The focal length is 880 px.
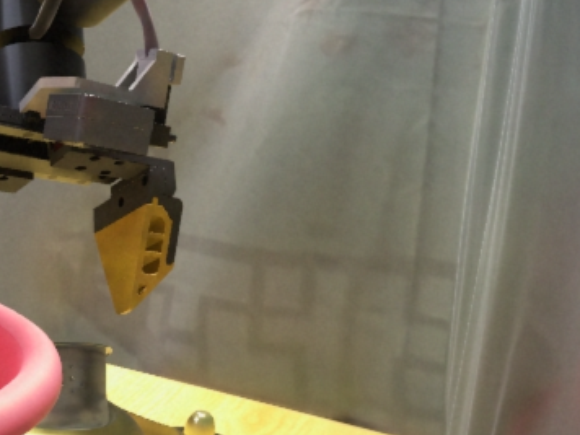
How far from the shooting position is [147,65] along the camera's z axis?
43.9 centimetres

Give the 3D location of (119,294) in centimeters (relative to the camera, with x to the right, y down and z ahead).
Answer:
(-9.8, 4.4, 50.3)

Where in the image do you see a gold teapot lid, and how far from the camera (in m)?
(202, 430), 0.693 m

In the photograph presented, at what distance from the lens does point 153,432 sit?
479mm

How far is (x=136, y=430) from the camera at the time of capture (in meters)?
0.460

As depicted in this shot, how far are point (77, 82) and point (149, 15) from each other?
2.14 inches

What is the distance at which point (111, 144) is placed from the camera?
1.360ft

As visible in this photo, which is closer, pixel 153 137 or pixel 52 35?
pixel 153 137

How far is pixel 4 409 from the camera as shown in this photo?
0.551 feet

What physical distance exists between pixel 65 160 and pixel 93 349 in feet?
0.343

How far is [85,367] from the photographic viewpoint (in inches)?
17.46

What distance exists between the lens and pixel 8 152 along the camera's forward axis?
0.468 metres

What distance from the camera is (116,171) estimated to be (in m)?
0.502

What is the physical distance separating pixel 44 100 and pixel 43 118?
0.021 metres

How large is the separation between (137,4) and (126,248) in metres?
0.144

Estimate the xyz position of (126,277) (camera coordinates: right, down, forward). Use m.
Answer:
(-0.094, 0.034, 0.501)
